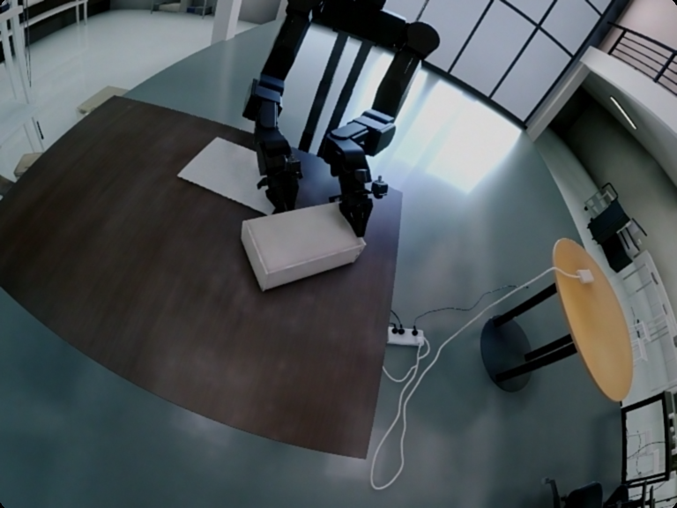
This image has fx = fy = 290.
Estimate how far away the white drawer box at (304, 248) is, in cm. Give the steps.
Actual size: about 15.4 cm
Edges: (293, 210), (313, 274)
Apparent size = sqrt((313 - 293)^2 + (274 - 210)^2) = 67 px
Distance from the camera = focal length * actual size / apparent size = 290 * 15.4 / 67 = 66.7 cm
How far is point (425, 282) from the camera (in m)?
1.770
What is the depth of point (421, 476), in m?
1.099
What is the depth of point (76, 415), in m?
0.740
